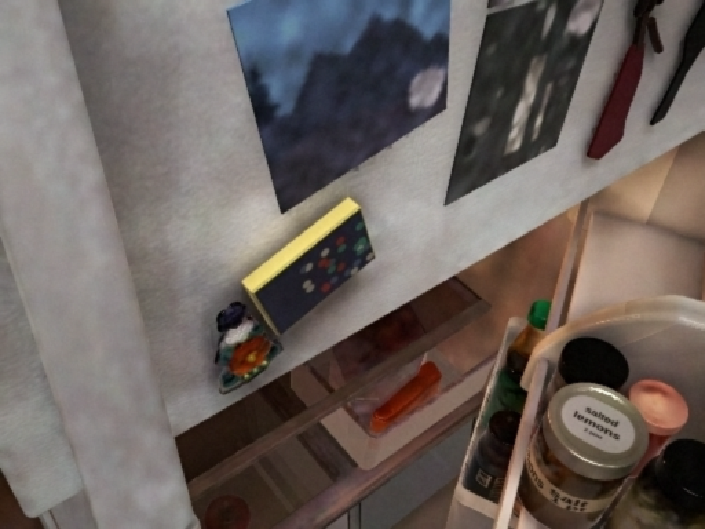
The image puts the dark blue magnet at pixel (284, 292) at a depth of 0.275 m.
Looking at pixel (682, 401) and pixel (576, 150), the one further back is pixel (682, 401).
From where the picture was taken, pixel (324, 201) is about 0.275 m away.
